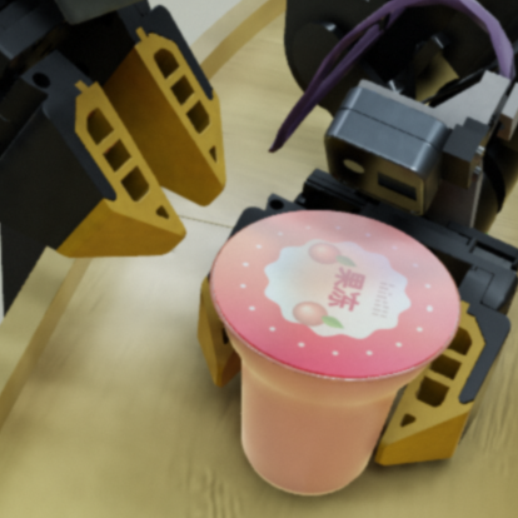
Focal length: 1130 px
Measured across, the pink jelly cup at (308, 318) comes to 76 millimeters.
